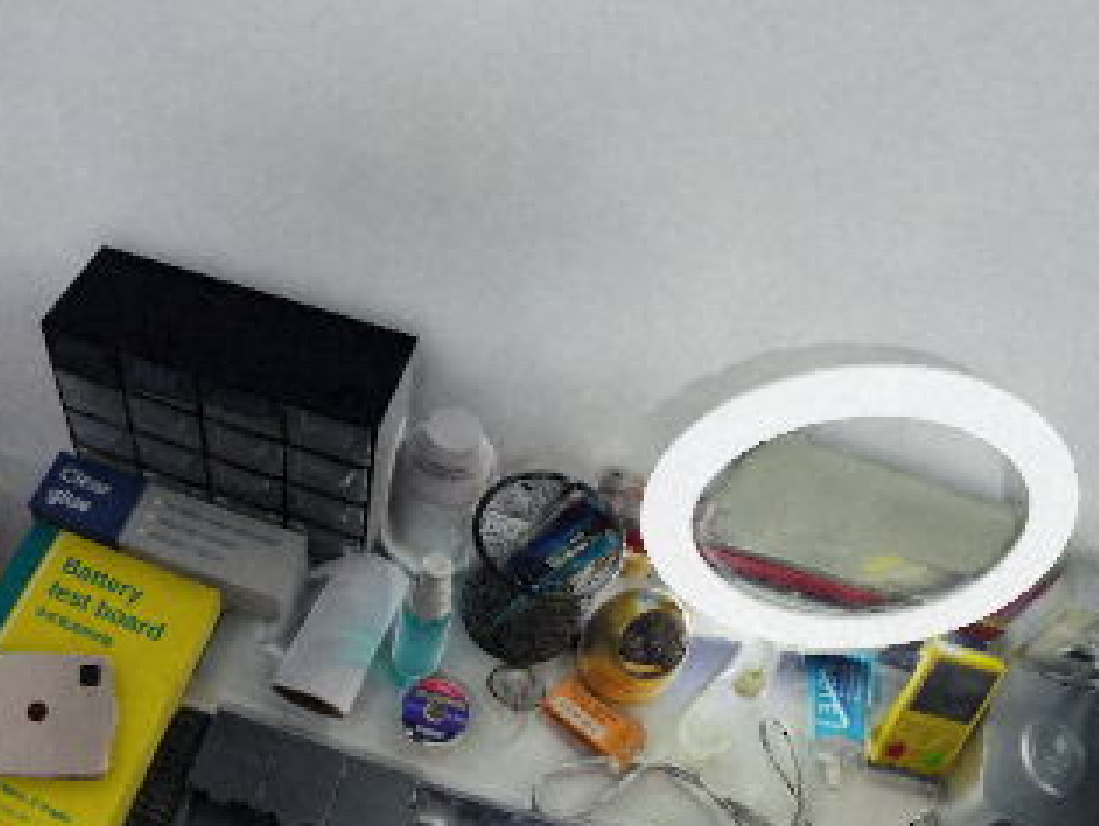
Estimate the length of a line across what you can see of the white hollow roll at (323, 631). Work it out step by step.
Physical size ≈ 10.6 cm
Edges: (290, 699), (363, 553)
Apparent size = √((363 - 290)² + (699 - 553)²) = 163 px
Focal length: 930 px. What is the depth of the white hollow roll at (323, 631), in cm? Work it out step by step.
Depth = focal length · physical size / apparent size = 930 · 10.6 / 163 = 60.5 cm
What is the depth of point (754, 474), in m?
0.56
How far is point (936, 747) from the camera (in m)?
0.56
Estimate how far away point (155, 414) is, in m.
0.54
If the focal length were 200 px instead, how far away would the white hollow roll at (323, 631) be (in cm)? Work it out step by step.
Depth = focal length · physical size / apparent size = 200 · 10.6 / 163 = 13.0 cm
